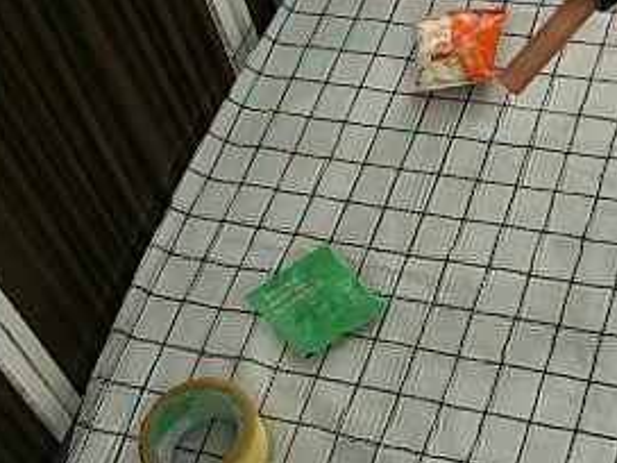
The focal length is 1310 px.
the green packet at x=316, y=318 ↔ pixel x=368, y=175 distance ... 17.6 centimeters
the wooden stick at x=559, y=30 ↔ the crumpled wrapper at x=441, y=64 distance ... 18.1 centimeters
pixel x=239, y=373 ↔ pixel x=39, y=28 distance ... 35.2 centimeters
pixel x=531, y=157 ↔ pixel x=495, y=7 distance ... 21.2 centimeters
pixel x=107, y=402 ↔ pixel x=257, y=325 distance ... 14.9 centimeters
